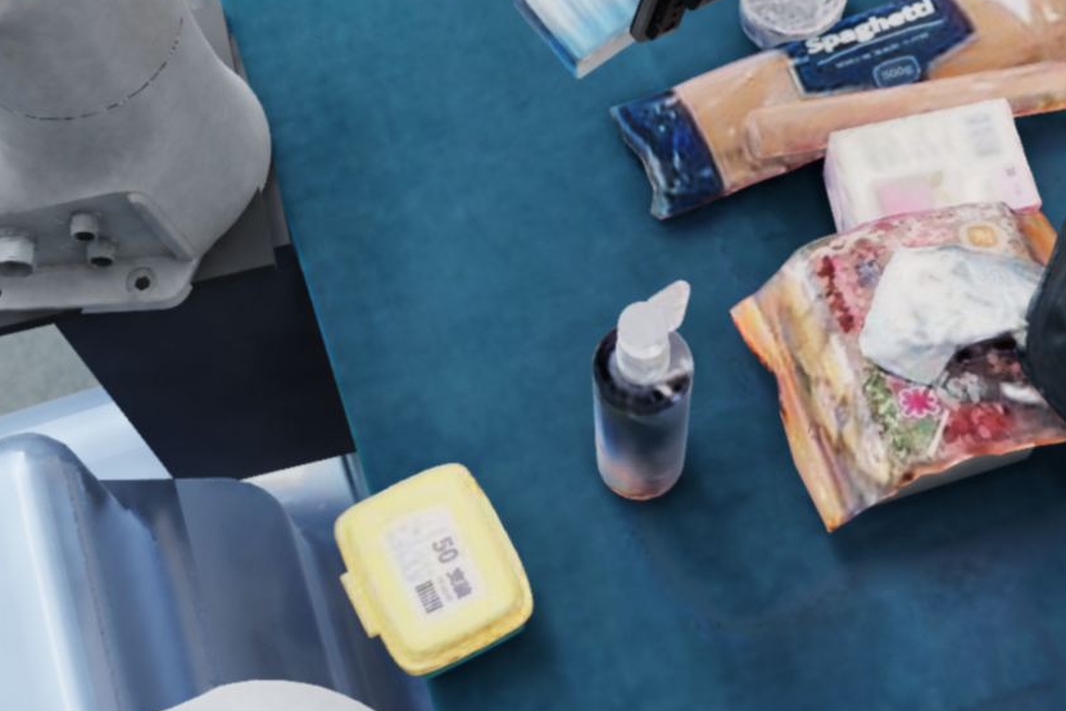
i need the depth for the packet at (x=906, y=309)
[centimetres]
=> About 84.5 centimeters
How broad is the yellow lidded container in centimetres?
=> About 8.1 centimeters
